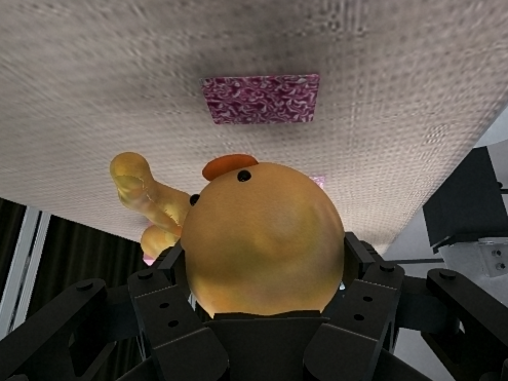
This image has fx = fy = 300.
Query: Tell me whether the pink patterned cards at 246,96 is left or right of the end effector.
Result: left
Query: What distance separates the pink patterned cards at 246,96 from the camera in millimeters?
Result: 229 millimetres
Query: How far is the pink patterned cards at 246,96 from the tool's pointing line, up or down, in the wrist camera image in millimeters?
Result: 84 millimetres up
